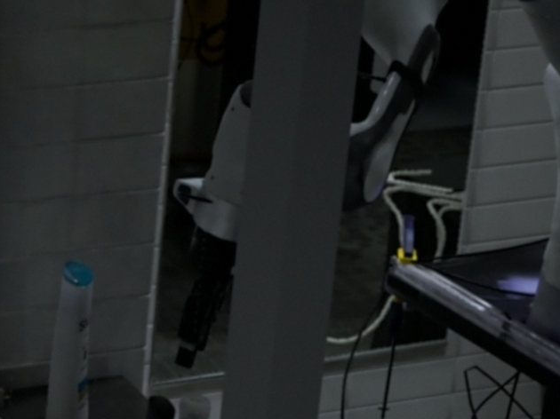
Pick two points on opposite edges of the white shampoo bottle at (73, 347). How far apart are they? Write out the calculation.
Real size ≈ 4.6 cm
Edge pixels: (52, 346), (87, 349)
Size in the image = √((87 − 52)² + (349 − 346)²) = 35 px
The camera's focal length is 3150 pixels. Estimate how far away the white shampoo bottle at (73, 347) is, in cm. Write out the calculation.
Distance from the camera = focal length × real size ÷ size in the image = 3150 × 4.6 ÷ 35 = 414.0 cm
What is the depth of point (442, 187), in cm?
559.6
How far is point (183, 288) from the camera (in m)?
5.433
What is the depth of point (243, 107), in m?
3.614
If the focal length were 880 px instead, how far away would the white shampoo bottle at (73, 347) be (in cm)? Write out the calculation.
Distance from the camera = focal length × real size ÷ size in the image = 880 × 4.6 ÷ 35 = 115.7 cm
